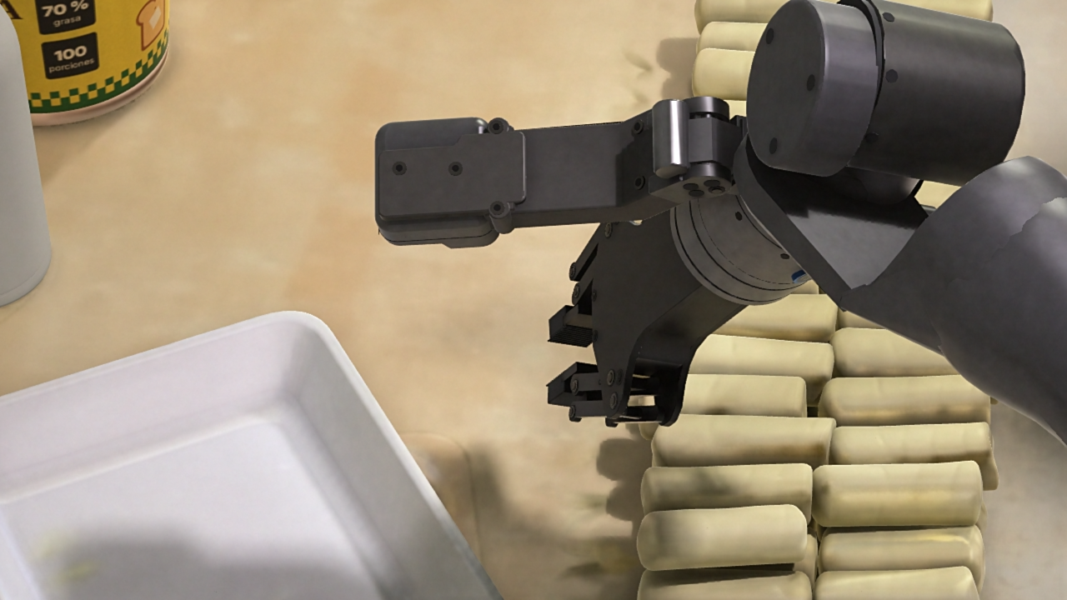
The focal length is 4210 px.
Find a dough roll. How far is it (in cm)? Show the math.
Position in the image: (929, 497)
Opposite edges: (896, 464), (897, 525)
Apparent size = sqrt((897 - 896)^2 + (525 - 464)^2) = 61 px
Real size ≈ 2.4 cm
Depth = focal length * real size / apparent size = 4210 * 2.4 / 61 = 165.6 cm
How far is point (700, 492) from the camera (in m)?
1.632
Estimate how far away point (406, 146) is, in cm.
147.5
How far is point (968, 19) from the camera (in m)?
1.411
